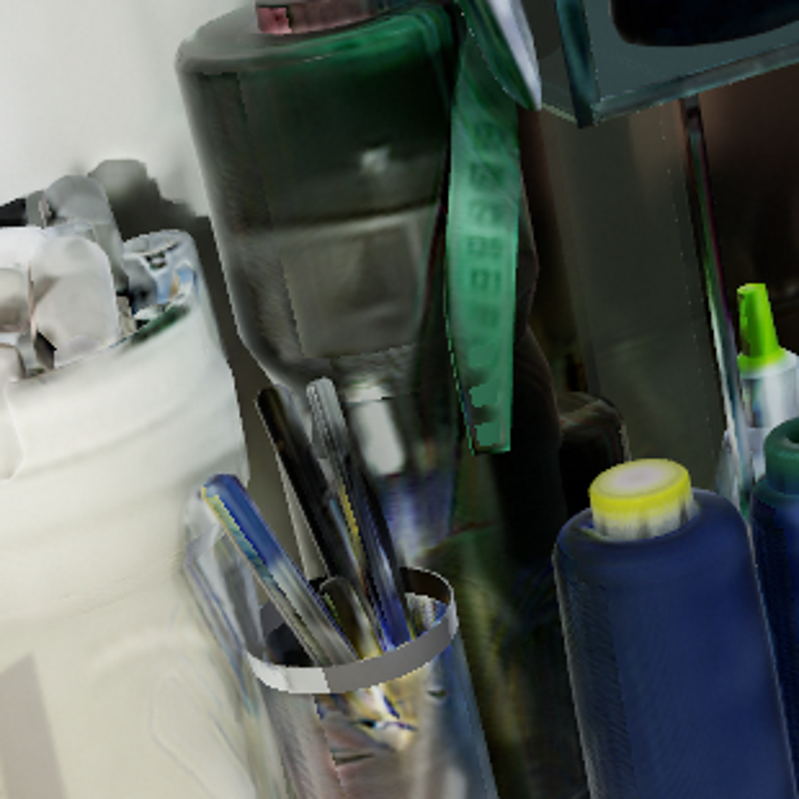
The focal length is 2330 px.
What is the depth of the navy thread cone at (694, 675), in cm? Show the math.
True span: about 5.2 cm
Opposite edges: (572, 696), (775, 662)
Span in the image = sqrt((775 - 572)^2 + (696 - 662)^2) = 206 px
Distance from the camera = focal length * true span / span in the image = 2330 * 5.2 / 206 = 58.8 cm
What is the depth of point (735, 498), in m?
0.64
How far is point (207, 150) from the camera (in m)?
0.60
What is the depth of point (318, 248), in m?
0.59
